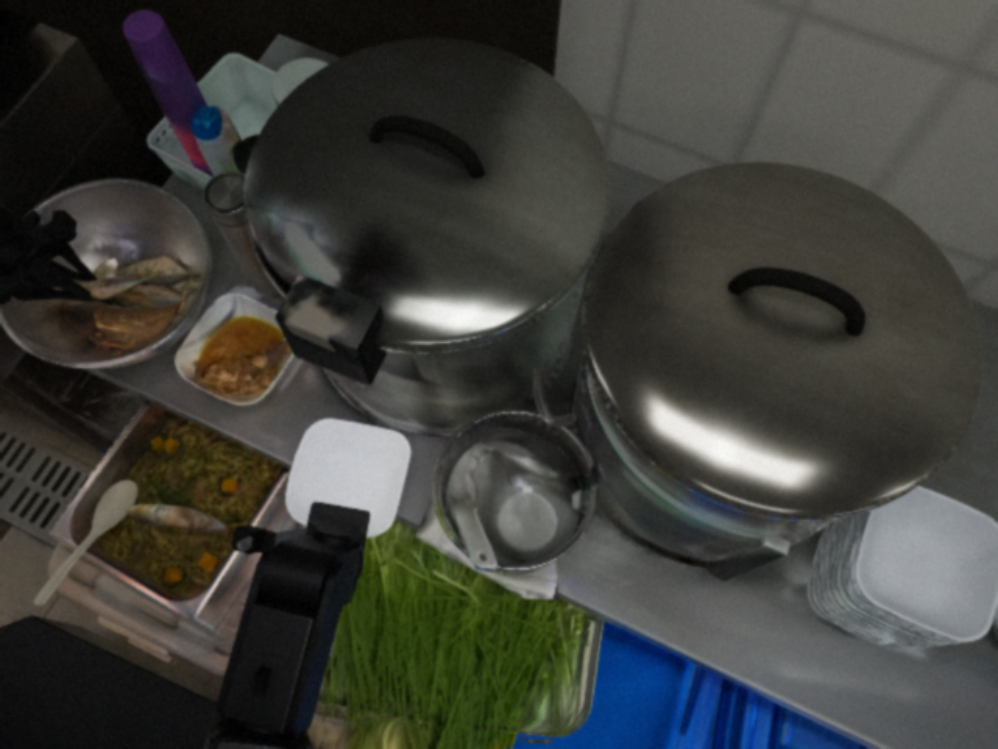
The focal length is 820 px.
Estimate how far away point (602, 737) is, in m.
1.382
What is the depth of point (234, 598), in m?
1.240
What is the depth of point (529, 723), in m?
1.122
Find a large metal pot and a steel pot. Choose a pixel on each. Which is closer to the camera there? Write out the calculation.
Large metal pot: pixel (753, 323), depth ≈ 79.2 cm
Steel pot: pixel (526, 500), depth ≈ 104.5 cm
Compare the depths: 79.2 < 104.5
Answer: large metal pot
